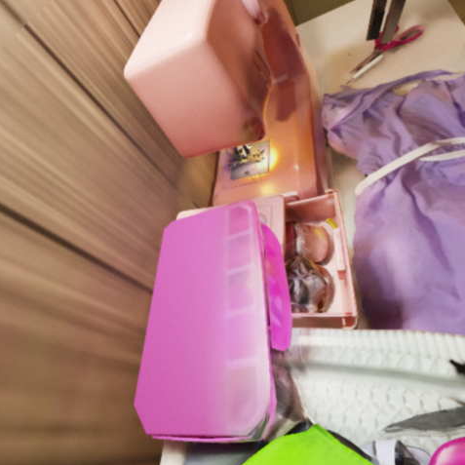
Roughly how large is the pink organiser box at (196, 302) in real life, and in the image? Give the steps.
Physical size: about 19.5 cm
Endpoints: (189, 216), (208, 442)
Apparent size = sqrt((208 - 189)^2 + (442 - 216)^2) = 227 px
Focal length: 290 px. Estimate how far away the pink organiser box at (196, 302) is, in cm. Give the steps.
Distance = focal length * physical size / apparent size = 290 * 19.5 / 227 = 24.9 cm
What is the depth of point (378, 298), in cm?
33.6
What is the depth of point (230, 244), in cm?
27.6
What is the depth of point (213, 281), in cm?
26.1
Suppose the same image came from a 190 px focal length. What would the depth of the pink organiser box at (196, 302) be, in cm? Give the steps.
Distance = focal length * physical size / apparent size = 190 * 19.5 / 227 = 16.3 cm
